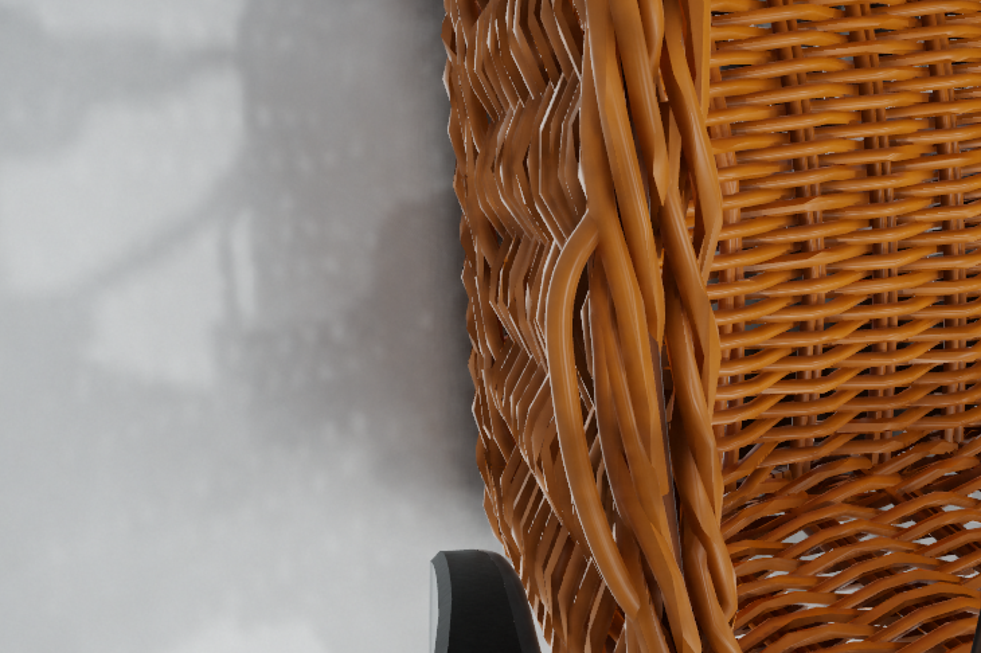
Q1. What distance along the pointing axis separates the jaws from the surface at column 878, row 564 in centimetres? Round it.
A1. 10 cm

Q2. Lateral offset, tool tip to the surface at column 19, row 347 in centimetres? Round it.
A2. left 9 cm

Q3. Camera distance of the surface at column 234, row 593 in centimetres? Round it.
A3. 22 cm

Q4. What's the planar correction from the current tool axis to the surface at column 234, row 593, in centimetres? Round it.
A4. left 5 cm, then down 6 cm

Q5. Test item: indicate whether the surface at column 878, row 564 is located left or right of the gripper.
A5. right

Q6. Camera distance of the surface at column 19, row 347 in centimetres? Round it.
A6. 20 cm

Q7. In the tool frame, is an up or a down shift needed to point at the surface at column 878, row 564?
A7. down

